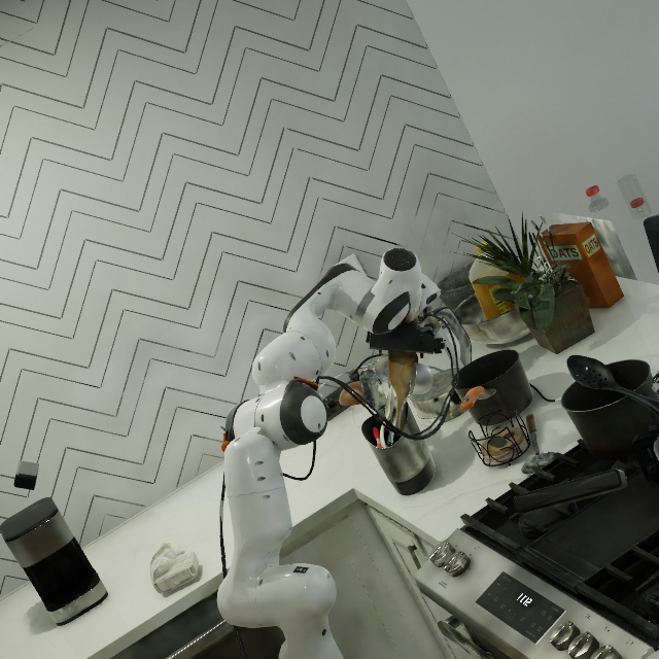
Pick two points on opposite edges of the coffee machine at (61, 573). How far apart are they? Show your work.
Physical size ≈ 28.9 cm
Endpoints: (22, 509), (85, 612)
Apparent size = √((85 − 22)² + (612 − 509)²) = 121 px
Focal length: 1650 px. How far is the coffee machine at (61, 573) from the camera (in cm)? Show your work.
Depth = focal length × physical size ÷ apparent size = 1650 × 28.9 ÷ 121 = 394.1 cm
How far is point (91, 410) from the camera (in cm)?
425.0
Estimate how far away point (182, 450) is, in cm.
434.8
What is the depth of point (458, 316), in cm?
428.5
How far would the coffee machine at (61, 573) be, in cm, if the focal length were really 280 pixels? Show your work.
Depth = focal length × physical size ÷ apparent size = 280 × 28.9 ÷ 121 = 66.9 cm
